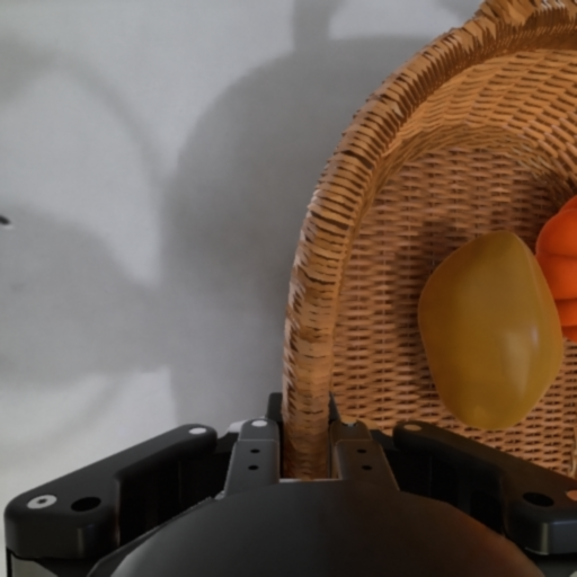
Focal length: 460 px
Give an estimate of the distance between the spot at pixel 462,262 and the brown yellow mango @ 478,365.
4.7 cm
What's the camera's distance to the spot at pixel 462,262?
21.1 cm
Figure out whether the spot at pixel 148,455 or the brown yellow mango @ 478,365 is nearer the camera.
The spot at pixel 148,455
